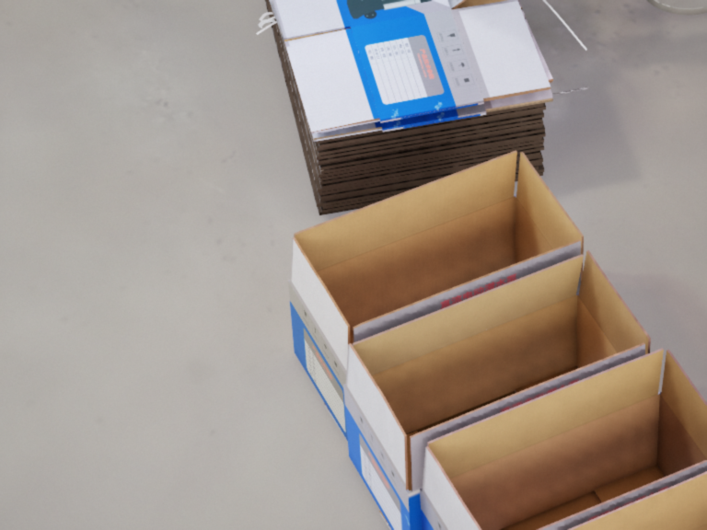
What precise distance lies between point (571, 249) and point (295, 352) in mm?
510

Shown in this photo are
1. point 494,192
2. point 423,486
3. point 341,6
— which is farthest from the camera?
point 341,6

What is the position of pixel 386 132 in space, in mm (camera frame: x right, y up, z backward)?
(53, 217, -4666)

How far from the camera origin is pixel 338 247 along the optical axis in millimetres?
4431

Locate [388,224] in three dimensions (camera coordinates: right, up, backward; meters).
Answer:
(0.054, 0.062, -4.447)

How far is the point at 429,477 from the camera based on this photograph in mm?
4091

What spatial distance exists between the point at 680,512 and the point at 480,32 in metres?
1.060

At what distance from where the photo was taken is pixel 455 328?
430.5 cm

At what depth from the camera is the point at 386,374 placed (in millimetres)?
4319

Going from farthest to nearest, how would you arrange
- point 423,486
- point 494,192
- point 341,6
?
point 341,6 → point 494,192 → point 423,486

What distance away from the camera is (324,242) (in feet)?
14.452

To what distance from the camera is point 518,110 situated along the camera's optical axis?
4.687 metres

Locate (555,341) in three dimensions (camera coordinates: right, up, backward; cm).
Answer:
(31.5, -12.0, -445.2)

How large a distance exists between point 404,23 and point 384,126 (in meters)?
0.223

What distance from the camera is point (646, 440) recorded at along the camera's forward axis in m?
4.321

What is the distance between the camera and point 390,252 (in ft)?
14.775

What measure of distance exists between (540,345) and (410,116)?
18.08 inches

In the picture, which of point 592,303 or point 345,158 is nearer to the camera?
point 592,303

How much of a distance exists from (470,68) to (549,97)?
0.450 feet

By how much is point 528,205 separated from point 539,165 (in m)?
0.302

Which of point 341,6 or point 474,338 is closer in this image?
point 474,338

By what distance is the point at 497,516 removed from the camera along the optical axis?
4283mm
